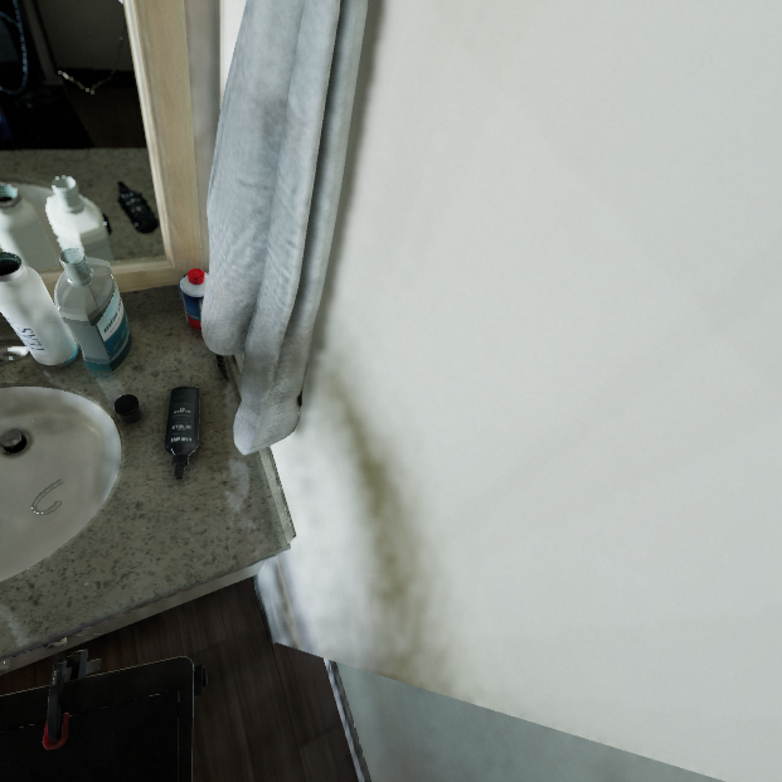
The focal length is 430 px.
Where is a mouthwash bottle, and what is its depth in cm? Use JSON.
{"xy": [103, 314], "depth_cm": 72.4}
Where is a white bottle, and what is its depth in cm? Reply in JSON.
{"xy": [4, 286], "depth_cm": 64.1}
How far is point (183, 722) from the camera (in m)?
0.688
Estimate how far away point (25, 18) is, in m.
0.478
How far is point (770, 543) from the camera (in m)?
0.114
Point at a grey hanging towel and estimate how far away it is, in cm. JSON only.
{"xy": [249, 309], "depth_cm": 39.4}
